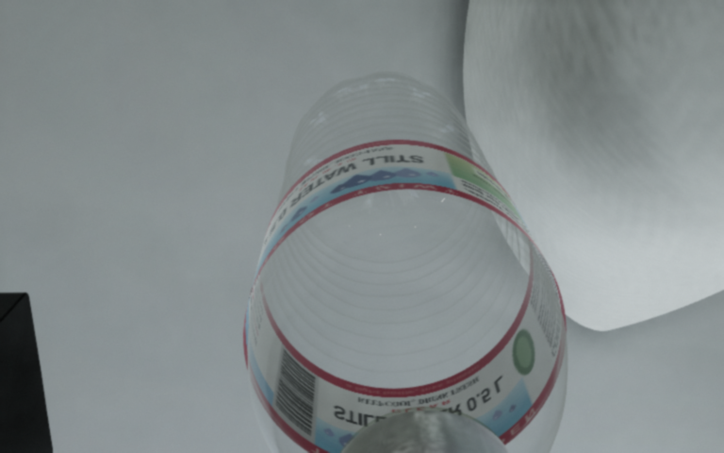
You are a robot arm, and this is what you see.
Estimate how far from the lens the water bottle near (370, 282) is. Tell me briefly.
About 5.6 in.
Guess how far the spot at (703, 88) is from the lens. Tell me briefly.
5.7 in or so.
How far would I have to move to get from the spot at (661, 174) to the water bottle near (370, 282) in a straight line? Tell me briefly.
2.7 in or so.
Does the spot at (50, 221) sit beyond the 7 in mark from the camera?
yes
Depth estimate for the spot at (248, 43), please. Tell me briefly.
About 11.4 in from the camera.
